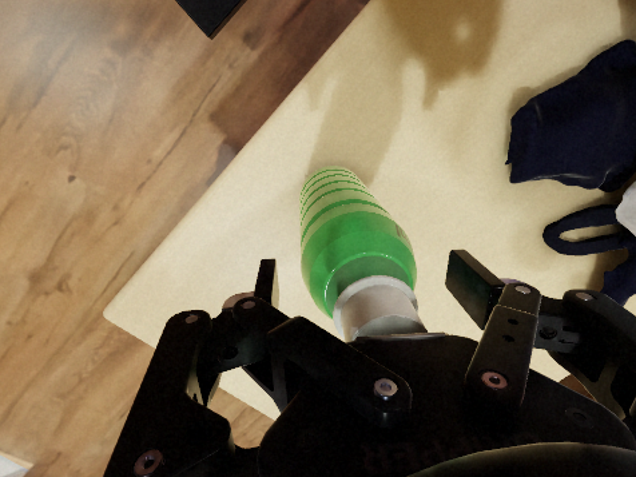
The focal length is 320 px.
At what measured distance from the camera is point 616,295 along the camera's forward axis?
331 millimetres

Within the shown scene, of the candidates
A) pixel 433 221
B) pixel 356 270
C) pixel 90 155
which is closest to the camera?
pixel 356 270

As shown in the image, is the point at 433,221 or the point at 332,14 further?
the point at 332,14

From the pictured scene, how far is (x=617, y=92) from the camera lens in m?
0.25

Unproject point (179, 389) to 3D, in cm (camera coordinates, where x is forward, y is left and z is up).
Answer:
(7.8, 3.4, -3.7)

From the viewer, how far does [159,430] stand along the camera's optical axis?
2.66 inches

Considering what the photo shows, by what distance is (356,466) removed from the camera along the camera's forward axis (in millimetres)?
62

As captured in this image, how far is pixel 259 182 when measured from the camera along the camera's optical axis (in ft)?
0.98

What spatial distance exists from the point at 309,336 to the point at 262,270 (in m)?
0.06

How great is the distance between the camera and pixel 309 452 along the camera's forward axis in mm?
65

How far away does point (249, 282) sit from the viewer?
1.113 feet

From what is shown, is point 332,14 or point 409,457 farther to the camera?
point 332,14

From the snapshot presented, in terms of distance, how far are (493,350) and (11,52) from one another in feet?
3.02

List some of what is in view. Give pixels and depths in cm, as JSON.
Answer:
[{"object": "dark navy garment", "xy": [628, 115], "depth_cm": 25.2}]

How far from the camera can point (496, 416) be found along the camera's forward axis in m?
0.07

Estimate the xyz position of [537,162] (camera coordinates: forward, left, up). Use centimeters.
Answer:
(27.2, -18.7, 6.5)

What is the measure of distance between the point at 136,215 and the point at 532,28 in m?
0.79

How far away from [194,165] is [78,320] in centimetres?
55.1
